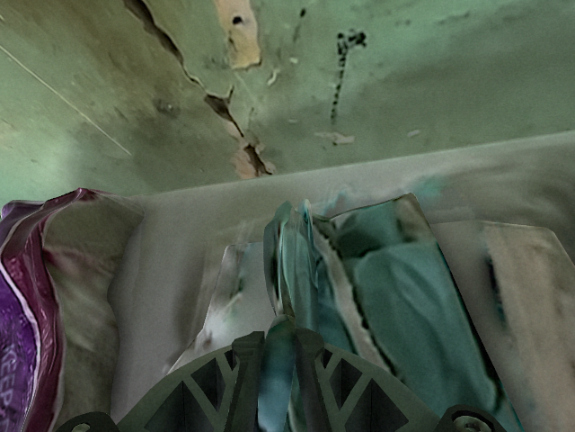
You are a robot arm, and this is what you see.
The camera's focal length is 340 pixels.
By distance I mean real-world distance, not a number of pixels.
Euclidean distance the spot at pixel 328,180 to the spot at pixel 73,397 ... 24.0 centimetres
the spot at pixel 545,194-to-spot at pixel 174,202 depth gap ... 15.6 centimetres
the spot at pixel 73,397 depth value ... 22.8 centimetres
